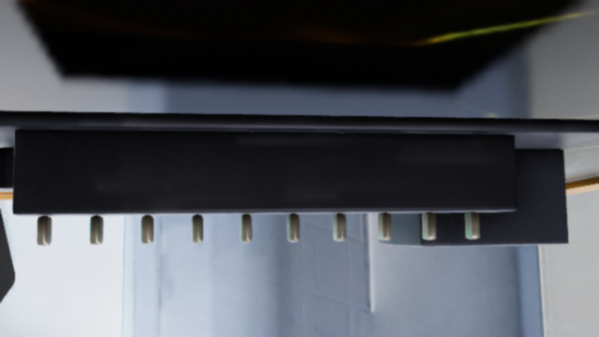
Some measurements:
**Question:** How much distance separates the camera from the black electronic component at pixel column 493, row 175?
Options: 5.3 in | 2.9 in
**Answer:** 2.9 in

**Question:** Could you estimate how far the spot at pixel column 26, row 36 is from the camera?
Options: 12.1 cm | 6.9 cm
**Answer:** 6.9 cm

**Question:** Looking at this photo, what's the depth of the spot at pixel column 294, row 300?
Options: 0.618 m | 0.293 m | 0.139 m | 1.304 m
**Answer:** 1.304 m

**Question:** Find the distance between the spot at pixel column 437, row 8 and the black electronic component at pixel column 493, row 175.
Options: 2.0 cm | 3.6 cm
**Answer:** 2.0 cm

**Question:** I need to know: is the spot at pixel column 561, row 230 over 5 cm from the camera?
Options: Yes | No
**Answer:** Yes

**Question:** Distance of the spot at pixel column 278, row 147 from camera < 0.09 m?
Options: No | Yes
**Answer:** Yes

